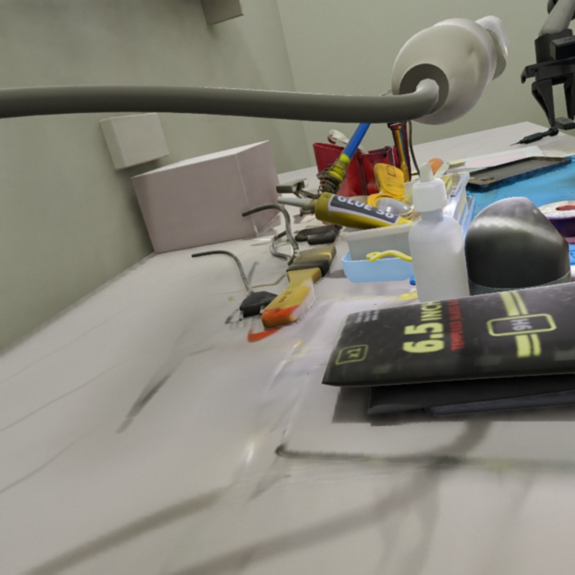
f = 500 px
Say which is more distant from the camera: the yellow flat paint brush at [302, 278] or the desk lamp at [434, 74]. the yellow flat paint brush
Estimate depth: the blue soldering iron at [345, 154]. A rough figure will do. 0.68 m
What's the depth of pixel [218, 564] in this frame? A rough figure will do. 0.20 m
How far away does pixel [266, 195] sit from the point where this was shot? A rough figure will do. 0.85 m
